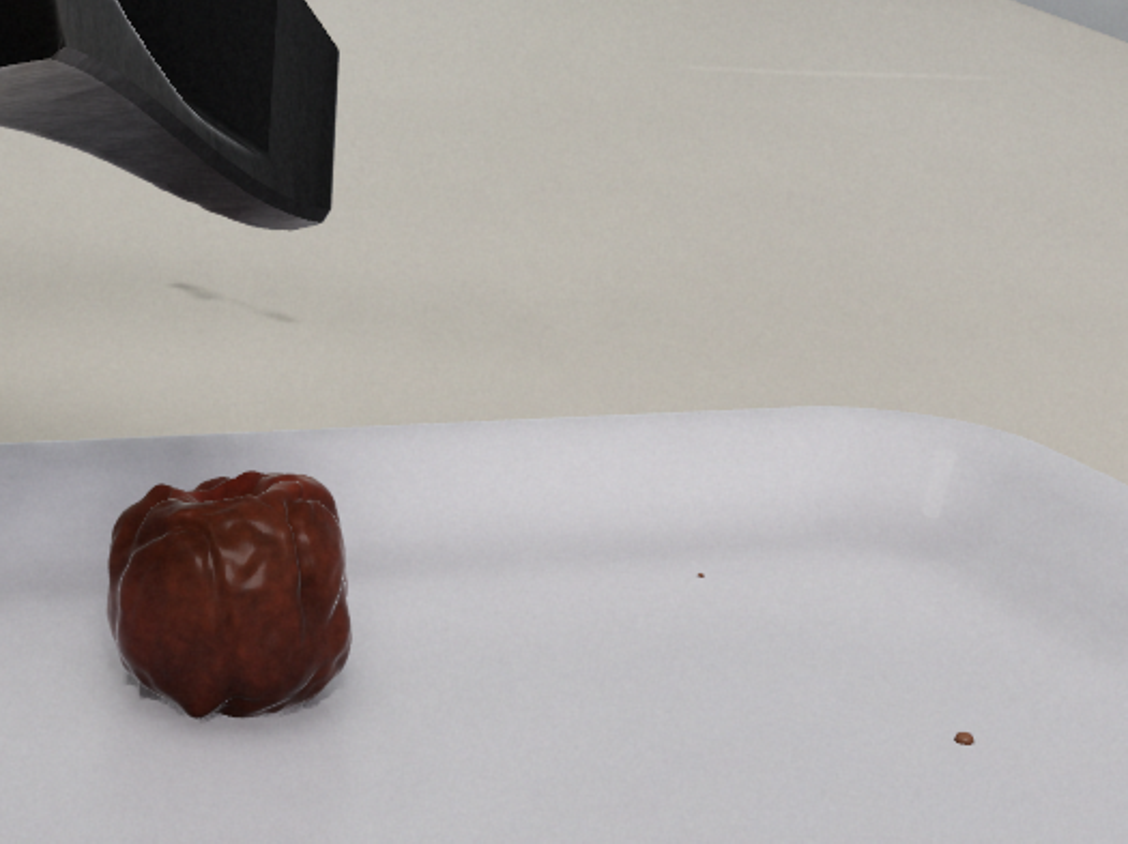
- distance camera to the dark red date seen at (263, 619): 30 cm
- true width of the dark red date seen at (263, 619): 3 cm
